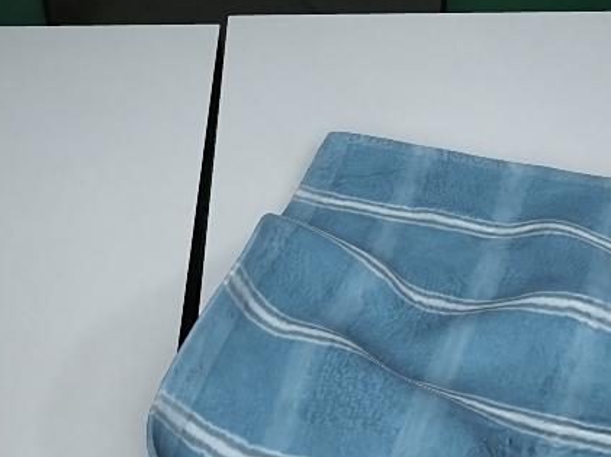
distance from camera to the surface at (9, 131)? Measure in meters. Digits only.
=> 0.529
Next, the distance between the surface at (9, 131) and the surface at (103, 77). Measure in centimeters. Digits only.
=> 6.7
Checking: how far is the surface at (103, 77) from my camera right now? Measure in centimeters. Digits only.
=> 57.1
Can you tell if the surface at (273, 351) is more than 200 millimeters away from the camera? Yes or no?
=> yes
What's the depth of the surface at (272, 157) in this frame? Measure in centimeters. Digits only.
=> 50.4
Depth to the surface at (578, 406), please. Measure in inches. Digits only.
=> 14.2
